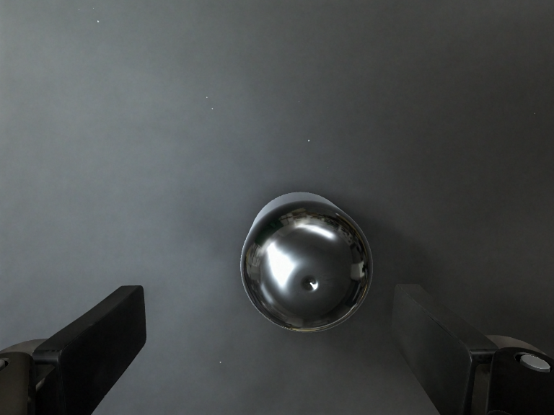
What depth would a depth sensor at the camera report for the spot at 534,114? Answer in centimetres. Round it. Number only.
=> 13
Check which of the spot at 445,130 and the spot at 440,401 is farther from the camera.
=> spot at 445,130
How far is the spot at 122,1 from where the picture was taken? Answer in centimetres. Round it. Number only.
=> 13
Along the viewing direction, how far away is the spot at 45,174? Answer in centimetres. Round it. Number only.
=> 14
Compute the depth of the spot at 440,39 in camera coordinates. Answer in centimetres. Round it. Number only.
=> 13
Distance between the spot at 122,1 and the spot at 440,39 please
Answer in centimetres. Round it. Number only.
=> 15
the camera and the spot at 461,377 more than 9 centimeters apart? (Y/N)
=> N
